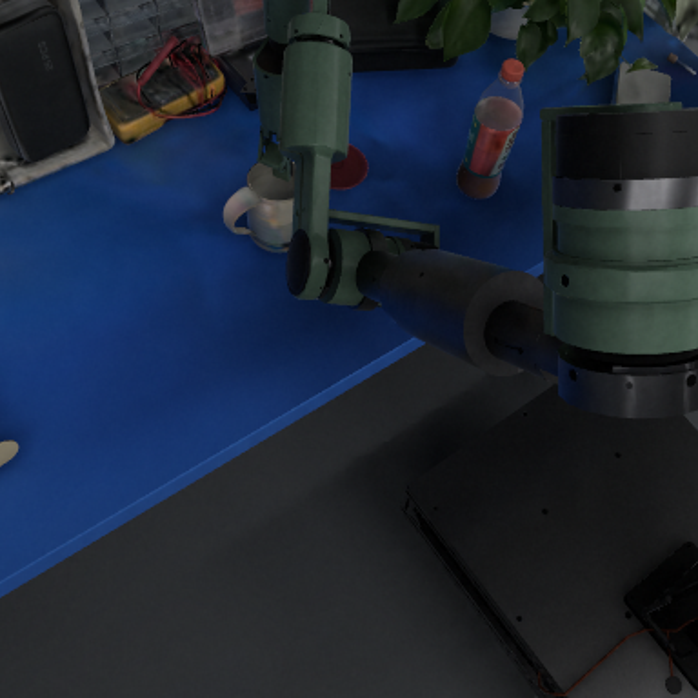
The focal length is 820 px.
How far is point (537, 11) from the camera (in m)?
1.146
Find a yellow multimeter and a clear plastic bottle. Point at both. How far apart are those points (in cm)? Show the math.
Yellow multimeter: at (164, 97), depth ~ 113.2 cm
Clear plastic bottle: at (502, 113), depth ~ 105.5 cm
Offset across the image ~ 46.7 cm
Depth offset = 113.2 - 105.5 = 7.7 cm
Total distance = sqrt(offset across the image**2 + depth offset**2) = sqrt(46.7**2 + 7.7**2) = 47.3 cm
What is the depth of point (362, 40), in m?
1.230
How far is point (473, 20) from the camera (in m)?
1.192
